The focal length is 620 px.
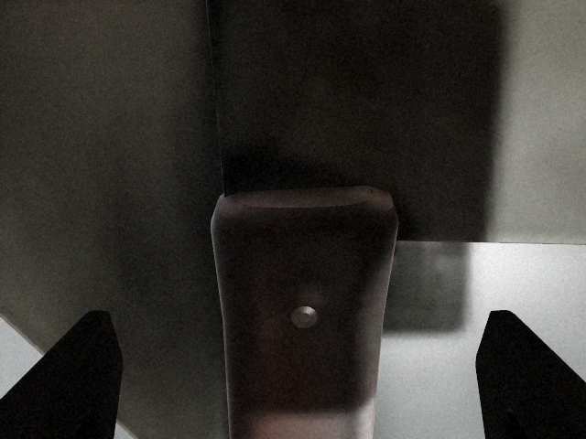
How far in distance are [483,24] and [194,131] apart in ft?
0.178

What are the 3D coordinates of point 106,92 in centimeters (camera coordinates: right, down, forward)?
(-3.4, -2.3, 11.3)

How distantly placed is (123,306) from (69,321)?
0.041 ft

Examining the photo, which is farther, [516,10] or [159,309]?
[159,309]

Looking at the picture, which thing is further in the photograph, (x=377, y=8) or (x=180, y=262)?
(x=180, y=262)

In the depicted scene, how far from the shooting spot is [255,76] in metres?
0.105

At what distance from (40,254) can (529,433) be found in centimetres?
9.7

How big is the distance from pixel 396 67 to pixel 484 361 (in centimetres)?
5.1

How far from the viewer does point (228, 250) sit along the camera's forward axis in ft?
0.356

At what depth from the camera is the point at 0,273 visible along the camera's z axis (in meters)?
0.129

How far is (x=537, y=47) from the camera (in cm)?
10.6

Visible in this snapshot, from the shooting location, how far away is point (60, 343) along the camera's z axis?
3.41 inches

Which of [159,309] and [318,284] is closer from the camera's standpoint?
[318,284]

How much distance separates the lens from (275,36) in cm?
10.2

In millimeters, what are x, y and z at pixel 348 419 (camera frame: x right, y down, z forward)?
(11, 40, 125)

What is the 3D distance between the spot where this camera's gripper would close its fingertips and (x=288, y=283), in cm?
1.1

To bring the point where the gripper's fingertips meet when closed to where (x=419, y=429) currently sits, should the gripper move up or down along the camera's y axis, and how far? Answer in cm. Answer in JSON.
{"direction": "down", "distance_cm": 3.1}

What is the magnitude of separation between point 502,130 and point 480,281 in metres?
0.035

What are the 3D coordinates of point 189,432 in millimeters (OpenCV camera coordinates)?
(-25, 51, 148)

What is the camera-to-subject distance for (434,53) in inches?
4.13

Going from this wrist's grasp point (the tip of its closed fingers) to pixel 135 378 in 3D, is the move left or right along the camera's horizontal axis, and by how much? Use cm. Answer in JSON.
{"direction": "left", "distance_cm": 3.7}

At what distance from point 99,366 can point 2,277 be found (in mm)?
49

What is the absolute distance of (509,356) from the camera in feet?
0.291

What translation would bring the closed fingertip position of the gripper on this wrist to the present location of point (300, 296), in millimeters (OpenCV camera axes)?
(0, -5, 10)

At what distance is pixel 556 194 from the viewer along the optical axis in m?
0.118
